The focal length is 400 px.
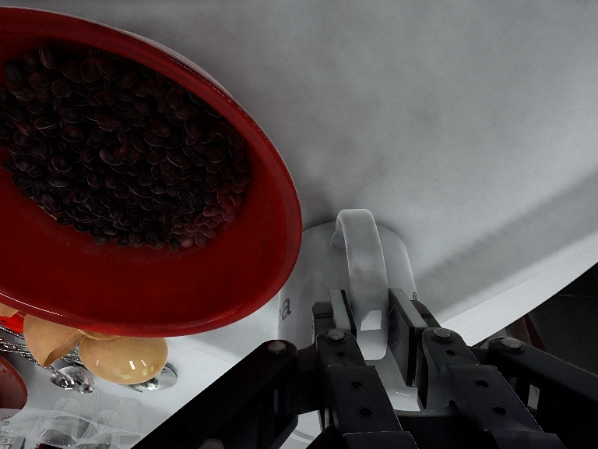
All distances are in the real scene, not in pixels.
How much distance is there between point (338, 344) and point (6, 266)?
0.172 m

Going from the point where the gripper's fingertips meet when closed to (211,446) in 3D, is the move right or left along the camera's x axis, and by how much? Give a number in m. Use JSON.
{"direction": "left", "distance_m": 0.045}

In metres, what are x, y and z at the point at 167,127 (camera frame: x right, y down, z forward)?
(-0.056, -0.041, 0.167)

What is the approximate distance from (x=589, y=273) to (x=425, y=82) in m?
1.636

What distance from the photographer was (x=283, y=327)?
8.13 inches

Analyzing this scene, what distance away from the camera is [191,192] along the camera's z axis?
0.195m

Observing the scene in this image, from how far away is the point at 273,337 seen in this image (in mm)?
314

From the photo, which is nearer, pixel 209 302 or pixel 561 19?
pixel 561 19

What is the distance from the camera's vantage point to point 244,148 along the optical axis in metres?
0.184

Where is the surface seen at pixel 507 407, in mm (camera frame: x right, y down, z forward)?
(44, 39, 84)

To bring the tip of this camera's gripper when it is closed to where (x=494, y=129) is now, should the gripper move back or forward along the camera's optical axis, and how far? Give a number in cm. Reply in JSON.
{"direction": "forward", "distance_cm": 2.5}

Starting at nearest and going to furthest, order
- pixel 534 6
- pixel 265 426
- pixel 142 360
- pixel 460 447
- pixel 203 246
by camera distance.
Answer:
pixel 460 447 → pixel 265 426 → pixel 534 6 → pixel 203 246 → pixel 142 360

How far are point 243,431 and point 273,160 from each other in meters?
0.080

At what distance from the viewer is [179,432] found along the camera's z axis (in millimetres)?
86

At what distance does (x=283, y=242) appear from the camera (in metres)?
0.163

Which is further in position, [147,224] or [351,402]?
[147,224]

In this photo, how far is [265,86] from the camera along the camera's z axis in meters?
0.175

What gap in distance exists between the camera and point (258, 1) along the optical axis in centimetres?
15.2

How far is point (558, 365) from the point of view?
4.19 inches

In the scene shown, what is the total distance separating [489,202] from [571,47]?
3.34 inches

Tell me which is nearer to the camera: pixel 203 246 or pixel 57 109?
pixel 57 109

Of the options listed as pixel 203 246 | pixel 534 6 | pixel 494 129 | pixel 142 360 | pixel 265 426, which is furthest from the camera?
pixel 142 360

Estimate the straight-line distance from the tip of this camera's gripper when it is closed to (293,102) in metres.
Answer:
0.098

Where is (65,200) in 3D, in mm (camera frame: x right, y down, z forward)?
(-116, -12, 195)

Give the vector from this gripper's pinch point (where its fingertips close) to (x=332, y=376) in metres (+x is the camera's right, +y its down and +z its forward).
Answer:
(-0.019, 0.000, -0.073)

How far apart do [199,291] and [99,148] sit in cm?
8.7

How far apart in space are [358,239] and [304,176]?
0.194 feet
